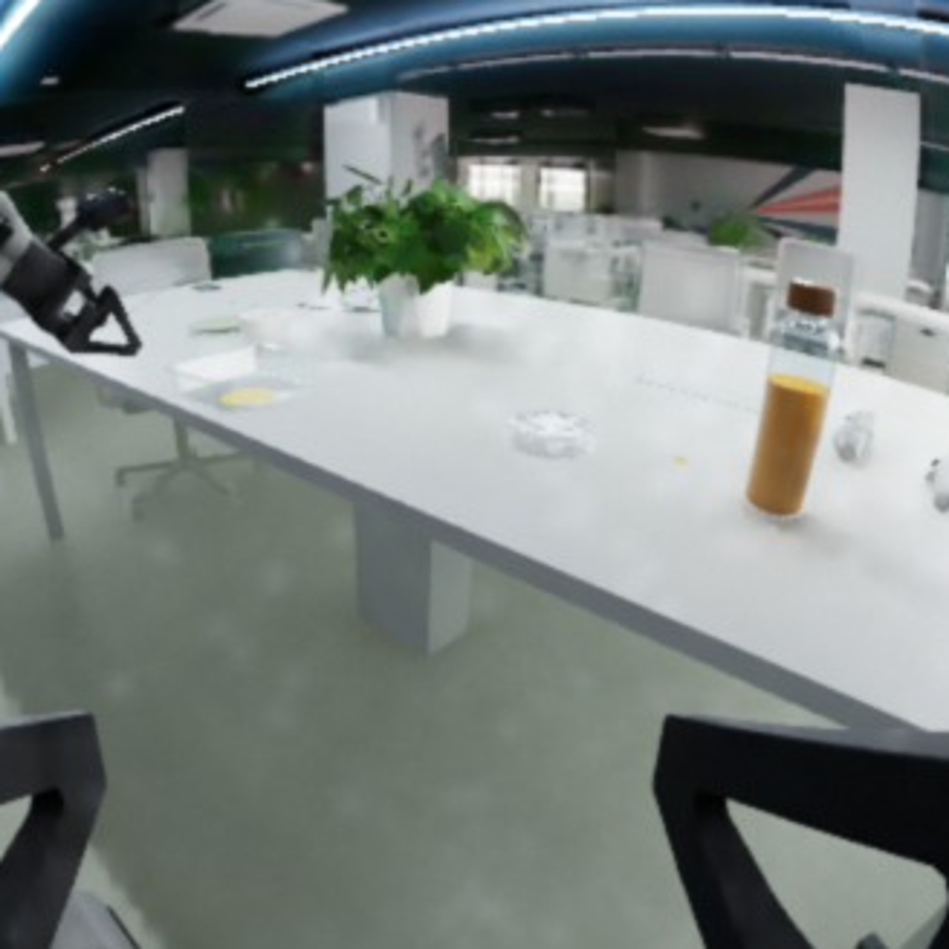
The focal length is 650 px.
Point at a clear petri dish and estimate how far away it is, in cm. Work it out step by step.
Location: (565, 429)
Edges: (507, 435), (595, 435)
Size in the image = 595 − 507 = 88 px
Physical size ≈ 9.8 cm
Depth = focal length × physical size ÷ size in the image = 650 × 9.8 ÷ 88 = 72.4 cm
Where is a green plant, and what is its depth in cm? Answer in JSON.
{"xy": [415, 253], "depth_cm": 101.9}
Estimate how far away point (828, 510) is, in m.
0.563
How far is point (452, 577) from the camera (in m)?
1.497
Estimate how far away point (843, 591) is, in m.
0.435
